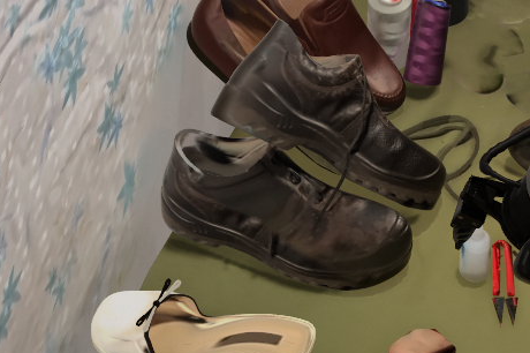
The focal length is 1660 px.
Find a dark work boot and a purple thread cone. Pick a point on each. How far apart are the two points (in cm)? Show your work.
Dark work boot: at (342, 142), depth ≈ 179.3 cm
Purple thread cone: at (432, 13), depth ≈ 199.9 cm
Gap across the image ≈ 17.0 cm
Depth gap = 199.9 - 179.3 = 20.6 cm
Straight-line distance = √(gap across the image² + depth gap²) = √(17.0² + 20.6²) = 26.7 cm
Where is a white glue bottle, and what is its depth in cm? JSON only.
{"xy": [476, 270], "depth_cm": 180.0}
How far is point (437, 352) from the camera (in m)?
1.687
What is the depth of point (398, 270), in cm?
180.3
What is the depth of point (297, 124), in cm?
176.2
